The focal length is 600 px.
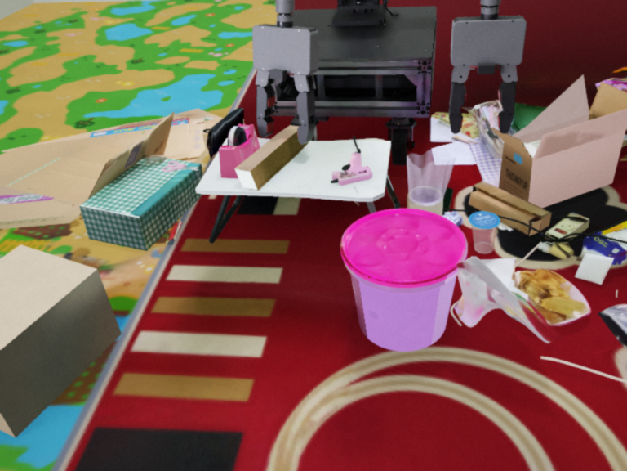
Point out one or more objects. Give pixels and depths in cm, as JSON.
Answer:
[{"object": "long brown cardboard container", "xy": [263, 168], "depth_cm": 158.4}, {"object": "green checked box", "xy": [140, 208], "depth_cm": 172.9}, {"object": "purple tub", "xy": [427, 322], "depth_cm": 129.4}]

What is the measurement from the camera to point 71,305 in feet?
4.297

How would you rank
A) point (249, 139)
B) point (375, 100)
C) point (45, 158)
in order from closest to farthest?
point (249, 139) → point (375, 100) → point (45, 158)

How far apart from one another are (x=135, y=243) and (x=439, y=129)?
3.855 ft

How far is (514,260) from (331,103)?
73.0cm

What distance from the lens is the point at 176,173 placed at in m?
1.883

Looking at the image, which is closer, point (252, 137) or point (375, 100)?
point (252, 137)

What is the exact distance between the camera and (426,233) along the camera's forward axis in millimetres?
1331

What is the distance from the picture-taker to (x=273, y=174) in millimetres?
1618

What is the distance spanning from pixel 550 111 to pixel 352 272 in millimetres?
932

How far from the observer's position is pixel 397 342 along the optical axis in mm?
1329

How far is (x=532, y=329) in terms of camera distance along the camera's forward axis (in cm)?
117.3

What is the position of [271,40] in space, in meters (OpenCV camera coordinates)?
(-0.110, -0.508, 1.559)

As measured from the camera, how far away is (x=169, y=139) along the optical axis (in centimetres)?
230.8

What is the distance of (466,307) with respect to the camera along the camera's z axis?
4.131ft

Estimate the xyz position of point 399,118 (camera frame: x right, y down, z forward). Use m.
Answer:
(0.275, -0.375, 1.911)

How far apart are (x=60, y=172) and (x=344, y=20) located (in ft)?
3.740

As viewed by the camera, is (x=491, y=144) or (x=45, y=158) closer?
(x=491, y=144)
